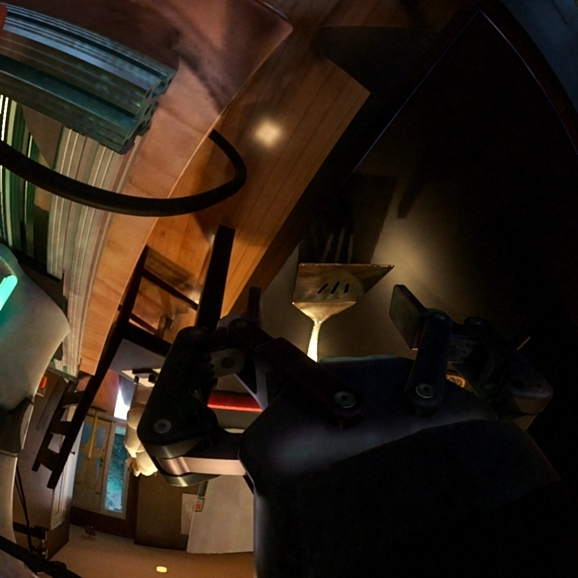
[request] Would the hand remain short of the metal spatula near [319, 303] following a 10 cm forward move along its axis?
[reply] No.
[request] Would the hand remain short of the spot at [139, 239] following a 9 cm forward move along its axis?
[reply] No.
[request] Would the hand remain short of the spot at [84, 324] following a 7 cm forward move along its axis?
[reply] Yes.
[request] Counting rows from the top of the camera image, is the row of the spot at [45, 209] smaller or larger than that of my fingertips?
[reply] Smaller.
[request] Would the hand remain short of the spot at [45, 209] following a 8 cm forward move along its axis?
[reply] No.
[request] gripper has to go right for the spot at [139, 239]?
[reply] No.
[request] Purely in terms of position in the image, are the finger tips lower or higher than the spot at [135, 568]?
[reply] Higher.
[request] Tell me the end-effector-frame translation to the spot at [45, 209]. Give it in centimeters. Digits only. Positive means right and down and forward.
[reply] [-22, -6, 3]
